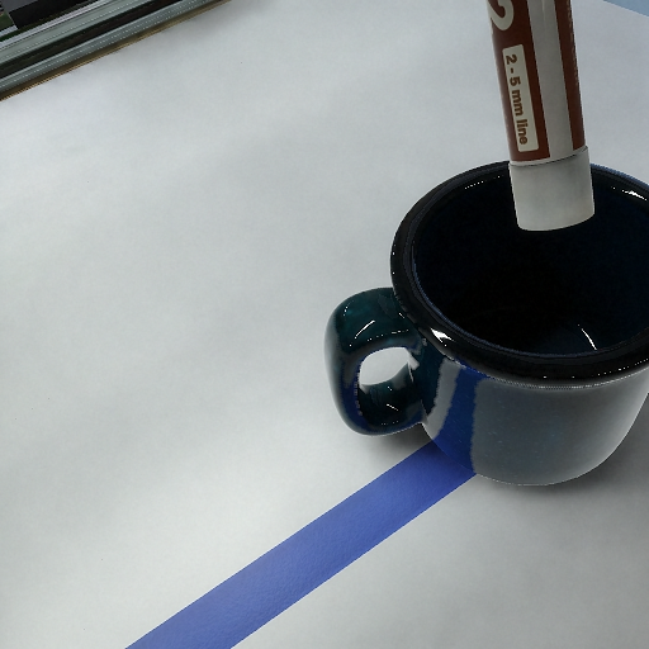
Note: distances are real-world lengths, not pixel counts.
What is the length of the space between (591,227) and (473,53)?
0.284 m

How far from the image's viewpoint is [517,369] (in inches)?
6.92

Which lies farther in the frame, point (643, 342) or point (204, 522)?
point (204, 522)

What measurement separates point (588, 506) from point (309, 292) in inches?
6.90

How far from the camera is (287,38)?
524 millimetres

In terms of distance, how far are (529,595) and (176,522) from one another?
5.84 inches

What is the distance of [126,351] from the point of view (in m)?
0.329

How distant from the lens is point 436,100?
42.9 cm

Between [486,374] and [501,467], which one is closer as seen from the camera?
[486,374]

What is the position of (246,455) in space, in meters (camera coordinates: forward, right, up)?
(0.277, -0.037, -0.061)

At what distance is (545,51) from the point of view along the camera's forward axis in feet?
0.411

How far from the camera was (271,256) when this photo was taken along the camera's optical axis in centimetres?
35.7

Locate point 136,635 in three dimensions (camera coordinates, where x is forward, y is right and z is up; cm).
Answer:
(23.6, -7.5, -12.4)

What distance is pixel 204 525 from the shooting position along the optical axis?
0.851 feet

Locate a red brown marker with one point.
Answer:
(521, 62)

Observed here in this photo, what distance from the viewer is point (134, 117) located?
483mm

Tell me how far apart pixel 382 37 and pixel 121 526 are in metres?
0.430

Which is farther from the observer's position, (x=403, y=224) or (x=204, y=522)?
(x=204, y=522)
